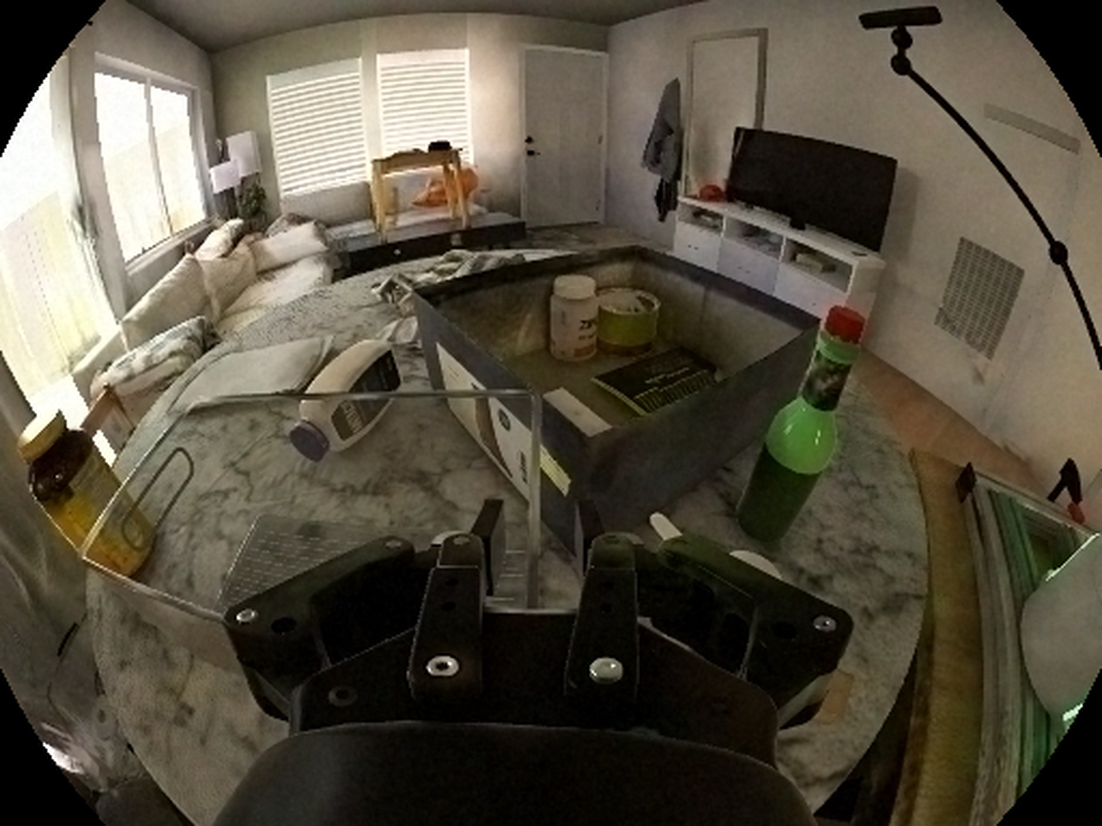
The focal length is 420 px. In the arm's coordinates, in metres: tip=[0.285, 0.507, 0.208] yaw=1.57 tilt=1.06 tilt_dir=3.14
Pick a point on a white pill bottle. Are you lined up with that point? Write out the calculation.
White pill bottle: pixel (571, 319)
Going straight down, the gripper lands at: (544, 639)
Error right in the picture ≈ 0.028 m
Error up in the picture ≈ 0.325 m
Picture right, in the arm's axes = (cos(yaw), sin(yaw)) = (cos(1.57), sin(1.57)) = (0.001, 1.000)
Picture up, in the arm's axes = (-sin(yaw), cos(yaw)) = (-1.000, 0.001)
Move = error right × picture right + error up × picture up = 0.028 × (0.001, 1.000) + 0.325 × (-1.000, 0.001) = (-0.325, 0.028) m
Target = tip + move = (0.285, 0.507) + (-0.325, 0.028) = (-0.040, 0.535) m
Length of the move = √((-0.325)² + 0.028²) = 0.326 m
Lined up (within 0.02 m)? 0.326 ≥ 0.02, so no
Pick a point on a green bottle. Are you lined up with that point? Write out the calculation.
Green bottle: pixel (767, 497)
Going straight down, the gripper lands at: (544, 639)
Error right in the picture ≈ 0.155 m
Error up in the picture ≈ 0.070 m
Picture right, in the arm's axes = (cos(yaw), sin(yaw)) = (cos(1.57), sin(1.57)) = (0.001, 1.000)
Picture up, in the arm's axes = (-sin(yaw), cos(yaw)) = (-1.000, 0.001)
Move = error right × picture right + error up × picture up = 0.155 × (0.001, 1.000) + 0.070 × (-1.000, 0.001) = (-0.070, 0.155) m
Target = tip + move = (0.285, 0.507) + (-0.070, 0.155) = (0.215, 0.662) m
Length of the move = √((-0.070)² + 0.155²) = 0.170 m
Lined up (within 0.02 m)? 0.170 ≥ 0.02, so no
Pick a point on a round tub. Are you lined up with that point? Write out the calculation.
Round tub: pixel (633, 317)
Going straight down, the gripper lands at: (544, 639)
Error right in the picture ≈ 0.100 m
Error up in the picture ≈ 0.336 m
Picture right, in the arm's axes = (cos(yaw), sin(yaw)) = (cos(1.57), sin(1.57)) = (0.001, 1.000)
Picture up, in the arm's axes = (-sin(yaw), cos(yaw)) = (-1.000, 0.001)
Move = error right × picture right + error up × picture up = 0.100 × (0.001, 1.000) + 0.336 × (-1.000, 0.001) = (-0.336, 0.100) m
Target = tip + move = (0.285, 0.507) + (-0.336, 0.100) = (-0.051, 0.607) m
Length of the move = √((-0.336)² + 0.100²) = 0.351 m
Lined up (within 0.02 m)? 0.351 ≥ 0.02, so no
